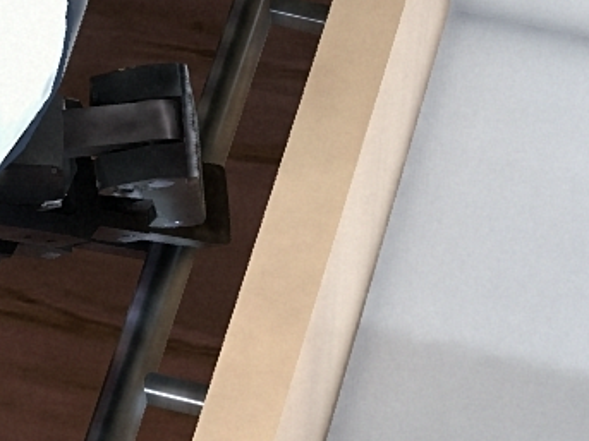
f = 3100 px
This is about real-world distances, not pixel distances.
Point (230, 431) and point (567, 179) are 19.7 centimeters apart.
Point (543, 182) and point (98, 332) are 87.8 centimeters apart.
Point (421, 345) and point (500, 4) are 12.1 centimeters apart.
When point (567, 179) and point (98, 332) are compared by distance to the camera, the closer is point (567, 179).
When point (42, 64) and point (500, 4) are compared by camera distance, the farther is point (500, 4).
The range from the camera to point (543, 182) is 86.6 centimeters.
Seen from the camera, point (421, 345) lies at a depth of 83.0 centimeters.
